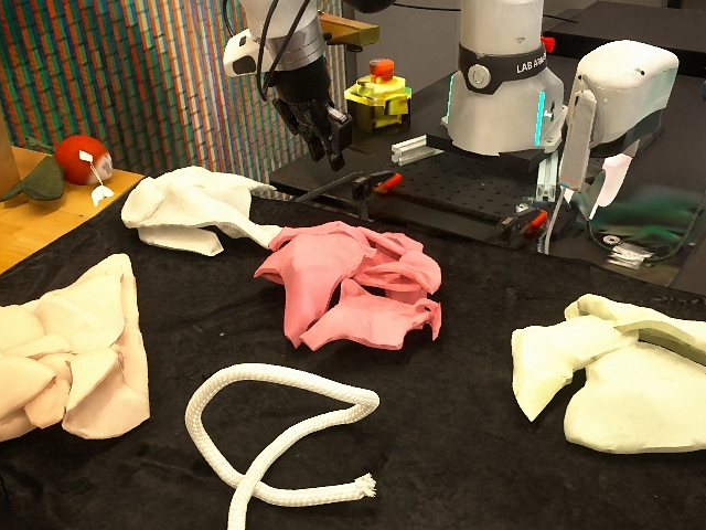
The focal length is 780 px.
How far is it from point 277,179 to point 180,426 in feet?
1.848

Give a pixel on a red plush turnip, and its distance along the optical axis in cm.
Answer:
[79,168], 111.0 cm

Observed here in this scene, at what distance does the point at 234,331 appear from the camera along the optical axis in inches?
32.32

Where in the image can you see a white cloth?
[200, 204]

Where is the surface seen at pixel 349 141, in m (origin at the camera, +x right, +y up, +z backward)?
(-0.005, 0.167, -1.060)

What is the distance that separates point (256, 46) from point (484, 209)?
0.366 meters

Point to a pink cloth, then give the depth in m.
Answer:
(417, 275), 0.797 m

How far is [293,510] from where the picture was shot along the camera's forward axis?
24.34 inches

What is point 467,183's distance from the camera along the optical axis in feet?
3.692

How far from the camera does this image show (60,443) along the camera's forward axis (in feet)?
2.285

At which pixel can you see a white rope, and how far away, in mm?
(355, 394), 614 mm

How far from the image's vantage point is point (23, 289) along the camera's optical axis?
0.910 m

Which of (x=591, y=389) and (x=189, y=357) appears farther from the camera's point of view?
(x=189, y=357)

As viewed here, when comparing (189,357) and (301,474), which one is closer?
(301,474)

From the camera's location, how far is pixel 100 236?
3.321ft

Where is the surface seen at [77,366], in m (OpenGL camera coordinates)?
(-0.240, -0.088, -0.689)

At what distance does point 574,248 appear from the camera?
984 millimetres

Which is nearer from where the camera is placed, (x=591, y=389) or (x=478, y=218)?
(x=591, y=389)

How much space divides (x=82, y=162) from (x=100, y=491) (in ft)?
1.945

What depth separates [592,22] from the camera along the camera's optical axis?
1.704 meters

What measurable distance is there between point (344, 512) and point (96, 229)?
1.907 ft
